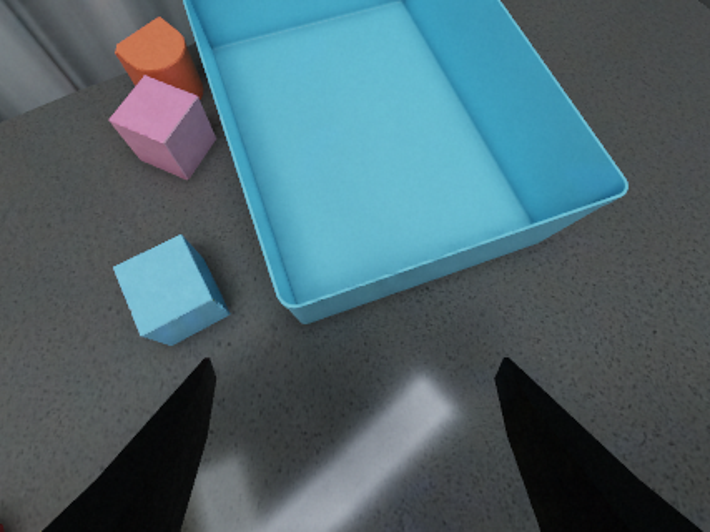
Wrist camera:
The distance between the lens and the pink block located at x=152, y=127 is thirty centimetres.
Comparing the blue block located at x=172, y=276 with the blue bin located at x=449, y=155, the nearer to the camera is the blue block.
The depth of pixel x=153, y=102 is thirty-one centimetres.
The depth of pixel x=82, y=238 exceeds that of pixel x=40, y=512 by seven centimetres.
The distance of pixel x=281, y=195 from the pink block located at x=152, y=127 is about twelve centimetres.
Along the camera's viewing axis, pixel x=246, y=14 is thirty-nine centimetres out.
